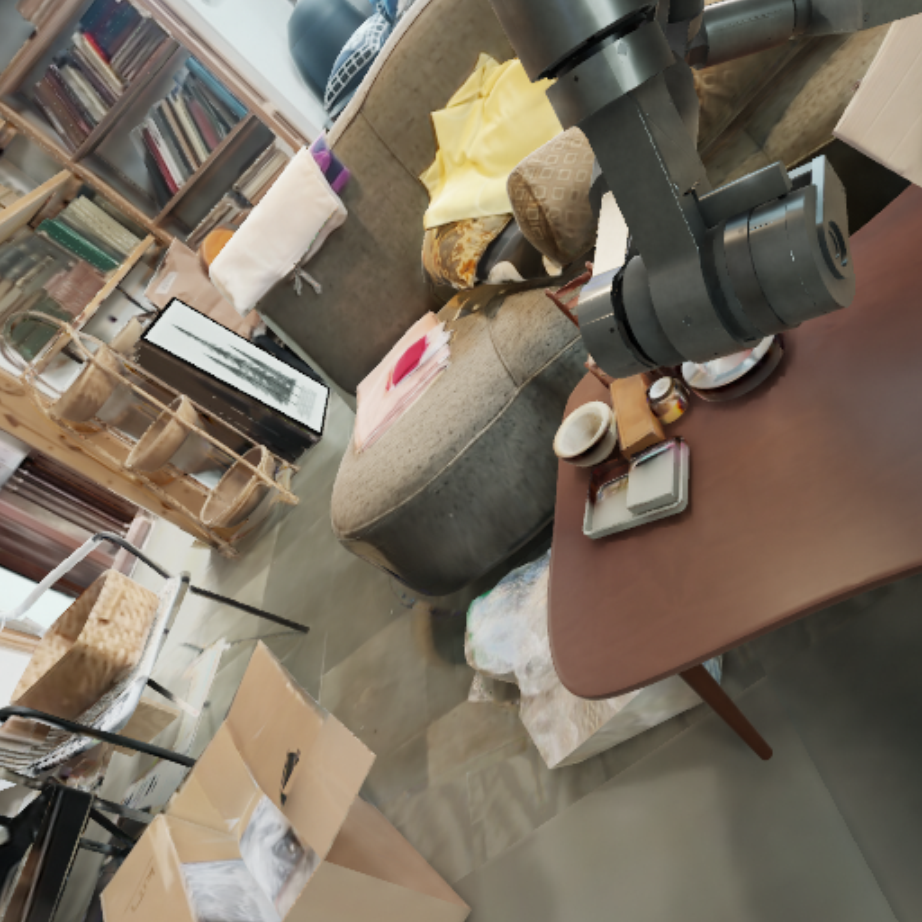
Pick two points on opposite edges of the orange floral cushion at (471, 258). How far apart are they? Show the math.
True size ~ 16.0 cm
Edge pixels: (466, 219), (475, 287)
Size in the image = sqrt((475 - 466)**2 + (287 - 219)**2) = 69 px
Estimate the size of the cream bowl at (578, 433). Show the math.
True size ~ 11.0 cm
Edge pixels: (562, 460), (611, 411)
Size in the image = sqrt((611 - 562)**2 + (460 - 411)**2) = 69 px
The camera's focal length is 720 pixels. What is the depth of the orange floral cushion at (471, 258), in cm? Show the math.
Distance from the camera = focal length * true size / size in the image = 720 * 16.0 / 69 = 167.0 cm
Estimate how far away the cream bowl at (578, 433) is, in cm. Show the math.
Distance from the camera = focal length * true size / size in the image = 720 * 11.0 / 69 = 114.8 cm
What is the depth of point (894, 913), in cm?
91.2
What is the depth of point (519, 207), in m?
1.365
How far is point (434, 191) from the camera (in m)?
1.810
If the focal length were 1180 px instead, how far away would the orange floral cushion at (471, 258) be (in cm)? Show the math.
Distance from the camera = focal length * true size / size in the image = 1180 * 16.0 / 69 = 273.6 cm
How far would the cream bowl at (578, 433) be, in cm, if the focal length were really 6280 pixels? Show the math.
Distance from the camera = focal length * true size / size in the image = 6280 * 11.0 / 69 = 1001.2 cm
